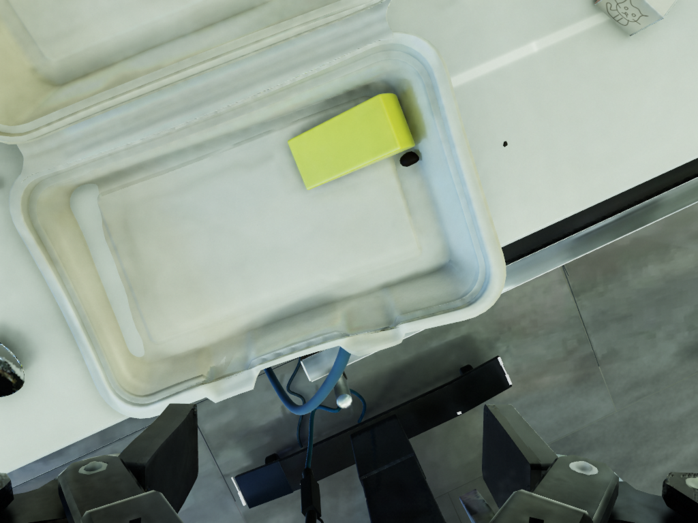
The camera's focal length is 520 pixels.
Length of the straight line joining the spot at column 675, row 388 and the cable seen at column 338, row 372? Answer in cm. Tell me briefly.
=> 128.0cm or so.
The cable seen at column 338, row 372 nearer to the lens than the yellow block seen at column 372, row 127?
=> No.
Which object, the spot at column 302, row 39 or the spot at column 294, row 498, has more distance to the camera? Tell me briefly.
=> The spot at column 294, row 498 is further.
